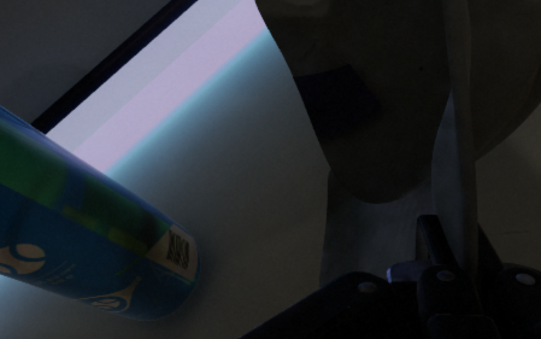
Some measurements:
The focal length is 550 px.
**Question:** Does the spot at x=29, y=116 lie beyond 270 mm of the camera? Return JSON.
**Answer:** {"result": true}

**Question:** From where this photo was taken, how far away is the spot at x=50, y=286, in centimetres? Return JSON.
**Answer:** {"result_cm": 31.7}

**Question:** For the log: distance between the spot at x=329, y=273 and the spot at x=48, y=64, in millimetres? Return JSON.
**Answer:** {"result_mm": 327}

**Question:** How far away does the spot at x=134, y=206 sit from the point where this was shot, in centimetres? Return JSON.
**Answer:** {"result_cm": 34.1}

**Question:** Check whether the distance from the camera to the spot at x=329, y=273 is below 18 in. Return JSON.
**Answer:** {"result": true}

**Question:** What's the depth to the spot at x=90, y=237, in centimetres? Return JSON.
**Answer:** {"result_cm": 30.6}

